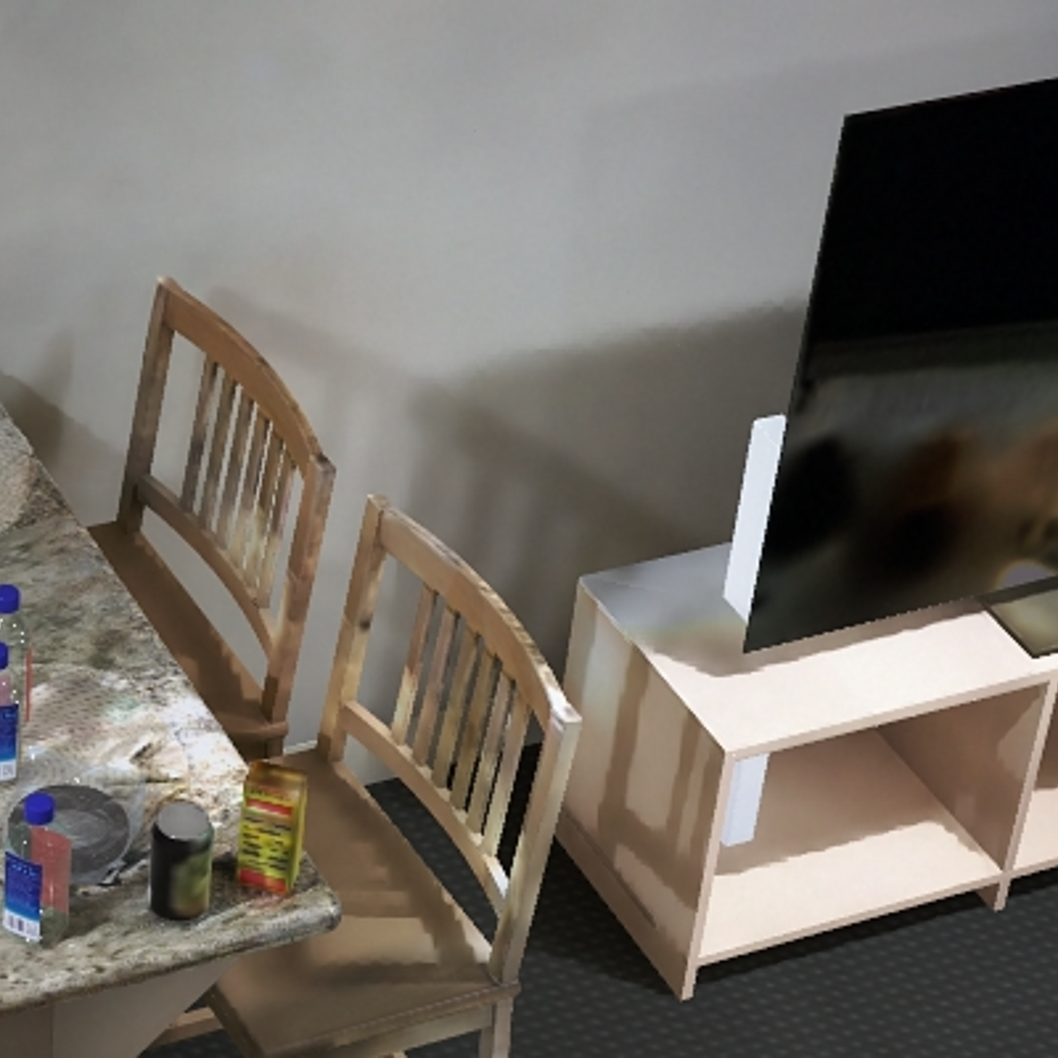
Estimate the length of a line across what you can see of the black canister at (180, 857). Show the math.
Real size ≈ 13.0 cm
Opposite edges: (176, 922), (185, 801)
Size in the image = √((185 − 176)² + (922 − 801)²) = 121 px
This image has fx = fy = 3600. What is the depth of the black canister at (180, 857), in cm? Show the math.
Depth = focal length × real size / size in the image = 3600 × 13.0 / 121 = 386.8 cm
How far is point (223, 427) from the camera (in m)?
4.660
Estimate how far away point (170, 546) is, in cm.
510.9
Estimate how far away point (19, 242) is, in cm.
469.1
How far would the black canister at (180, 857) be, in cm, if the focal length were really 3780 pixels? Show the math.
Depth = focal length × real size / size in the image = 3780 × 13.0 / 121 = 406.1 cm
